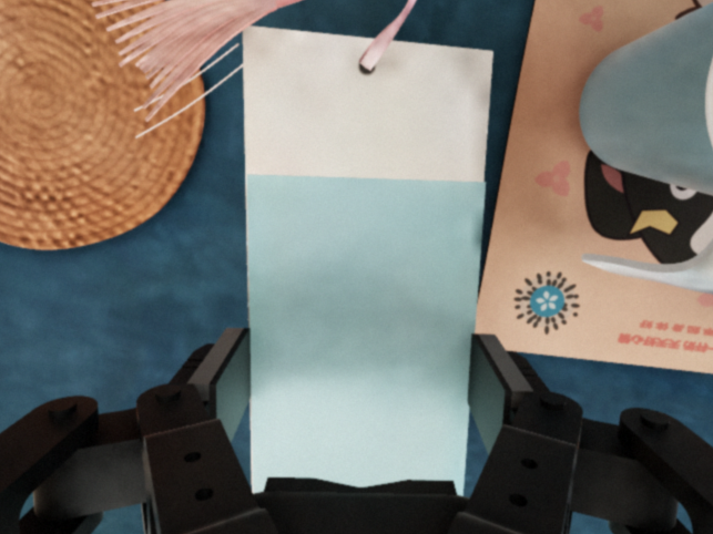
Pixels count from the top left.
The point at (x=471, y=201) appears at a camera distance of 5 inches.
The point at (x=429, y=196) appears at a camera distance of 5 inches.
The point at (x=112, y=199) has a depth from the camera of 10 inches.
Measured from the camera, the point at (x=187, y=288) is 10 inches away.
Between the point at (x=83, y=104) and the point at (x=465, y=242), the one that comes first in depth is the point at (x=465, y=242).
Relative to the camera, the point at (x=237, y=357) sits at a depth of 5 inches.
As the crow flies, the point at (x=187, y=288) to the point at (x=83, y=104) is 4 inches.
